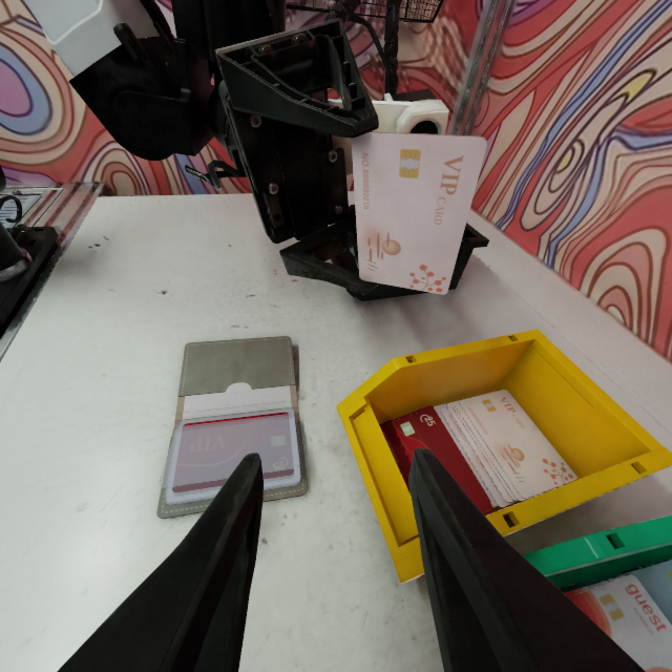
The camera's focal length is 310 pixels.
- Let me know the depth of the yellow bin at <432, 380>.
- about 253 millimetres
- Guess how far the grey card holder at <251, 390> is from the lens.
- about 286 millimetres
- the pink card at <407, 213> further from lens than point <25, 380>
- nope
- 300 millimetres: is point <373, 149> farther than that from the camera?
- nope
- Is distance camera to point <506, 418> smaller than 400 millimetres?
- yep
- Point <360, 122> is how far from the camera?
- about 124 millimetres
